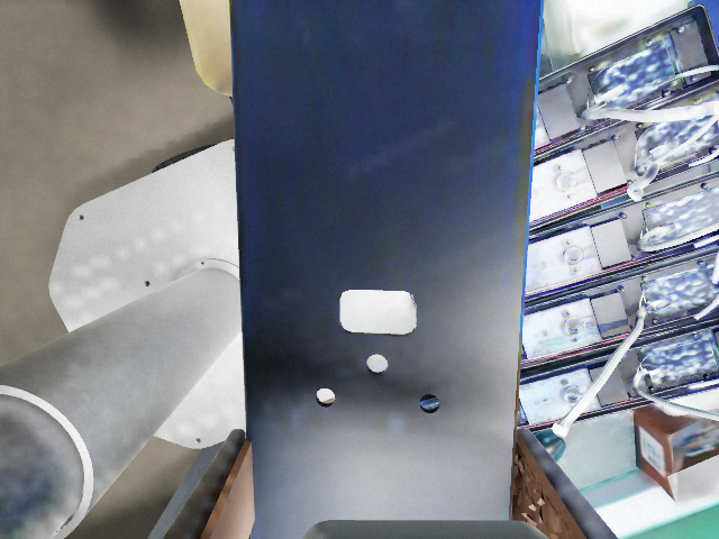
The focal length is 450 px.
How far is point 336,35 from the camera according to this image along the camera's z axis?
0.11m

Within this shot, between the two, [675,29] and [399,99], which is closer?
[399,99]

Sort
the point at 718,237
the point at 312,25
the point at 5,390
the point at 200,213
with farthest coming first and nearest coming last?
the point at 200,213
the point at 718,237
the point at 5,390
the point at 312,25

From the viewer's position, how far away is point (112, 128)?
1246 mm

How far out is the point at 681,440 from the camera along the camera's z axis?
1.961 ft

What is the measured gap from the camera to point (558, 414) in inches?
21.03

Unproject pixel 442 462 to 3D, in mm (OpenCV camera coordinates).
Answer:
(22, 51, 120)

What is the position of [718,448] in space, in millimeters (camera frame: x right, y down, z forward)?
(457, 228, 574)

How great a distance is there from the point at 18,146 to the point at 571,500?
1.57 metres

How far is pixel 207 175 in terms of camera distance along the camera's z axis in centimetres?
89.6

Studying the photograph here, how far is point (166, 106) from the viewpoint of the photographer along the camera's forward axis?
1.24m

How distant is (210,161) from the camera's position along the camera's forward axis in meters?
0.89

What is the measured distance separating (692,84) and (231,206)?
2.451ft

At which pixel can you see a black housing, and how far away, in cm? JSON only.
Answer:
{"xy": [582, 90], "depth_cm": 46.3}

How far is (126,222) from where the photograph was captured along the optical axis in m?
0.91

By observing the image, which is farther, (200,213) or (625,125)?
(200,213)

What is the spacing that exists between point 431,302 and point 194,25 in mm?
520

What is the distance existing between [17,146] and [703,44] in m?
1.53
